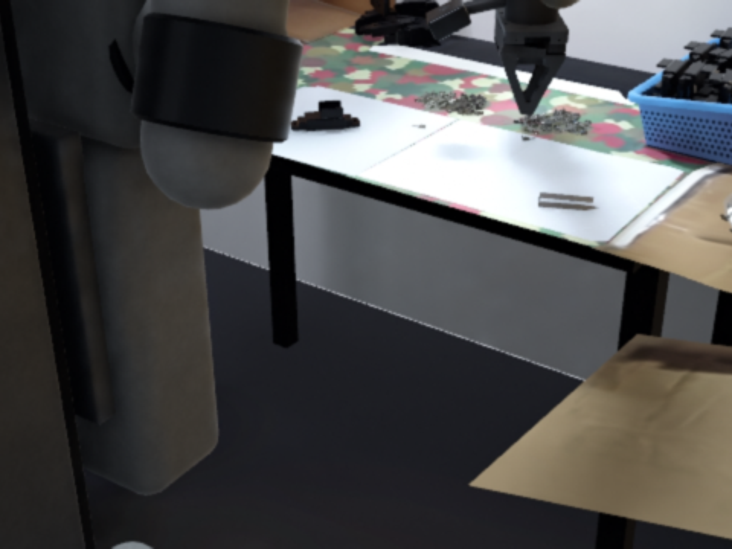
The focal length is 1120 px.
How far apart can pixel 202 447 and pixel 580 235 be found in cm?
39.9

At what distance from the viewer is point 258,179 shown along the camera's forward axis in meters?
0.67

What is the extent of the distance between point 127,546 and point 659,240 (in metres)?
0.71

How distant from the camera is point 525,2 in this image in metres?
1.15

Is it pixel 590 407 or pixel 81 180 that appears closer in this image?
pixel 81 180

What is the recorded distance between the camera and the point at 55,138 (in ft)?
2.31

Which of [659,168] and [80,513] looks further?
[659,168]

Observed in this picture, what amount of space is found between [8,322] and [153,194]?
4.94 inches

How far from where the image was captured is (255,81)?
63.6 cm

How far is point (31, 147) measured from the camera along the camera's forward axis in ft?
2.32

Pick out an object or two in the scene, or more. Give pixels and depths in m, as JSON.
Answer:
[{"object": "white work board", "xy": [493, 174], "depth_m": 1.158}]

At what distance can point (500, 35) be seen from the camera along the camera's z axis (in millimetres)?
1189

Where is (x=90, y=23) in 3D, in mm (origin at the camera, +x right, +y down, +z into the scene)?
(-167, -152, 679)

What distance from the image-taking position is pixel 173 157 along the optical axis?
64.6cm

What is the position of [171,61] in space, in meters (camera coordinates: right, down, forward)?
(-0.110, -0.120, 0.631)

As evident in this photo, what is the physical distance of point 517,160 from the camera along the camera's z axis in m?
1.19

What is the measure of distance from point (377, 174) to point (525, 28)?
213 millimetres
